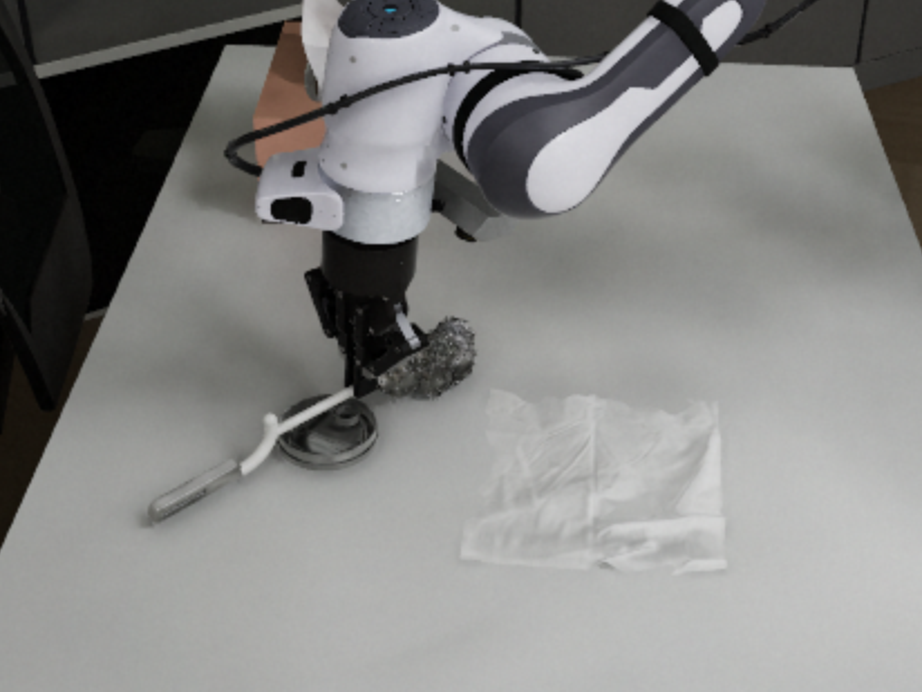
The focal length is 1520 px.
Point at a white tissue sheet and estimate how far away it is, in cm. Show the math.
Location: (531, 513)
Endpoints: (490, 477), (720, 489)
Size in pixels = √((720 - 490)² + (489 - 477)²) = 230 px
Real size ≈ 18.8 cm
Depth = focal length × real size / size in pixels = 1520 × 18.8 / 230 = 124.2 cm
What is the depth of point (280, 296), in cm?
144.7
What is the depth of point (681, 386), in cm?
135.9
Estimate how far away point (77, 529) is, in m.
1.167
